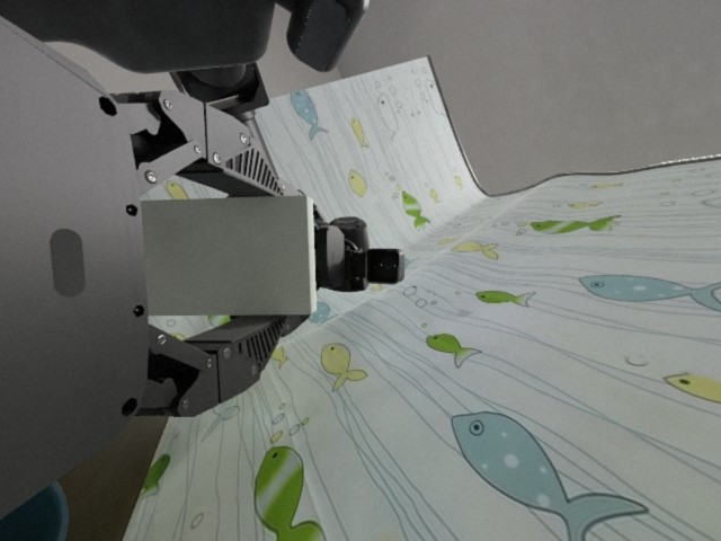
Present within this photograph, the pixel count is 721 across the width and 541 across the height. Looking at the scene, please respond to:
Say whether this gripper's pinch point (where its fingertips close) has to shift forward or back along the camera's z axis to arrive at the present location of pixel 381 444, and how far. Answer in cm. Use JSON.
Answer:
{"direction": "forward", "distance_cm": 10.5}

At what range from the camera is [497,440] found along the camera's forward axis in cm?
25.5

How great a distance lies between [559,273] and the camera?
425mm

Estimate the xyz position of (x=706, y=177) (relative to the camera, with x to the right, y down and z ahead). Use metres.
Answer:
(0.688, -0.184, 0.488)

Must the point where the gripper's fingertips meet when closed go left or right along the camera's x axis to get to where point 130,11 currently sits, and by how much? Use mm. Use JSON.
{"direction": "left", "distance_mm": 167}

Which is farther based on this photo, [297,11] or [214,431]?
[214,431]

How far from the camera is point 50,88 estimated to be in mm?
55

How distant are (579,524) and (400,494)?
0.475 ft

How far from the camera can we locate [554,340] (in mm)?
316

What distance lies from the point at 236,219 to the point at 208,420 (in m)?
0.551

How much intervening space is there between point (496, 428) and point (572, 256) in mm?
351

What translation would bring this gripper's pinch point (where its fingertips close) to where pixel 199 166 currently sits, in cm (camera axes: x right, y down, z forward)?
(-0.7, -3.5, -8.3)

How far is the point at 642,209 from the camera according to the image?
48.6cm

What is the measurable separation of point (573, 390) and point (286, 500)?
1.096 ft

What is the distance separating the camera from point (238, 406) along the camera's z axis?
1.827 feet

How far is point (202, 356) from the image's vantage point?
0.113 meters

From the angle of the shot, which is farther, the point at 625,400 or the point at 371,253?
the point at 371,253

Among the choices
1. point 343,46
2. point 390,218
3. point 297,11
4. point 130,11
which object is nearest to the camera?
point 130,11

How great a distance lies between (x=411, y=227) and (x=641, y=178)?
603 mm

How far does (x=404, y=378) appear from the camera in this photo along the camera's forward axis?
372mm

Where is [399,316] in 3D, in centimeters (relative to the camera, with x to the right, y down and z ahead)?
(7.7, 8.7, 51.1)

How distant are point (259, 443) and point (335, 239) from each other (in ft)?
1.089

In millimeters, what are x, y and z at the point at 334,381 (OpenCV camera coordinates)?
(-42, 190, 472)

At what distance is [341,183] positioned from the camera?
0.869 metres

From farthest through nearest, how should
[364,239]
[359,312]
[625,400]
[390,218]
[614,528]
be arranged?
1. [390,218]
2. [359,312]
3. [364,239]
4. [625,400]
5. [614,528]

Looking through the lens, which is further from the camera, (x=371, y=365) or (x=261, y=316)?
(x=371, y=365)

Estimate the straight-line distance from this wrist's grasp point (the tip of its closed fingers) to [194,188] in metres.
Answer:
0.642
